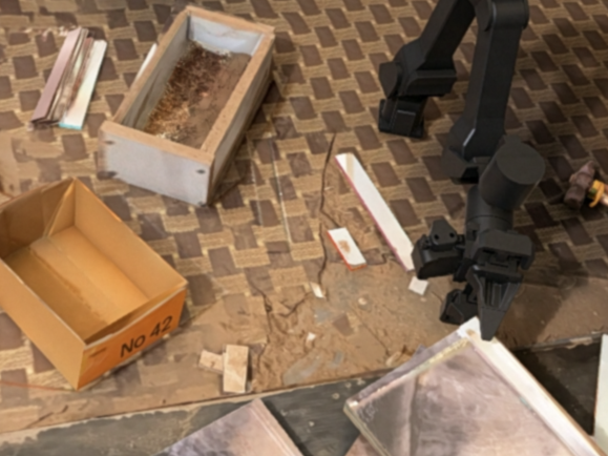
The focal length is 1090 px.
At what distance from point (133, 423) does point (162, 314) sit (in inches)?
5.03

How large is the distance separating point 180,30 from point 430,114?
14.97 inches

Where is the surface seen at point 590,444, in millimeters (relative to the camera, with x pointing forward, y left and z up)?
(1134, -297, -225)

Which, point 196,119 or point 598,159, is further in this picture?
point 598,159

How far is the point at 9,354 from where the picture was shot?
1.22 m

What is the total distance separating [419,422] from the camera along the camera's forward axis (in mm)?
1135

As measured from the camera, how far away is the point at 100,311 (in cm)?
127.6

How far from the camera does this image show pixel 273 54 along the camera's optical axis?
1.63 meters

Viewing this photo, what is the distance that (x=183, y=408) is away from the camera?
1.19 m

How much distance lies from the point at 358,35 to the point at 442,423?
75.0 centimetres

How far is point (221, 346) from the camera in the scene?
4.178ft

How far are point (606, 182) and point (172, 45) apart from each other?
64.3 cm

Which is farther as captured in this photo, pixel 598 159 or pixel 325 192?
pixel 598 159

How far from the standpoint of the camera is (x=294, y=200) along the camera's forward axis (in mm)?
1443

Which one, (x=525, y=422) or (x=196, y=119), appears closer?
(x=525, y=422)

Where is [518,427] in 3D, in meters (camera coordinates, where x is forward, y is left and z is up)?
(1.144, -0.224, -0.208)

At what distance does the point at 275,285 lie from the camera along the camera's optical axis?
1345mm
